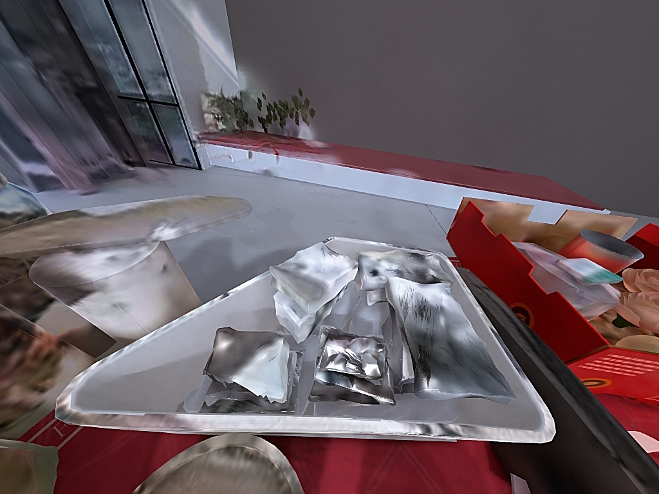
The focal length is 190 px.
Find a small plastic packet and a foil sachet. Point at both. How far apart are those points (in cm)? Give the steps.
Small plastic packet: pixel (326, 266), depth ≈ 14.8 cm
Foil sachet: pixel (342, 353), depth ≈ 11.4 cm
Difference across the image ≈ 5.0 cm
Depth difference = 14.8 - 11.4 = 3.4 cm
Total distance = √(difference across the image² + depth difference²) = √(5.0² + 3.4²) = 6.0 cm
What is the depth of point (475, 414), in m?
0.141
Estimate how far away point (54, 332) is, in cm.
20.2
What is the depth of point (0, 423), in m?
0.157
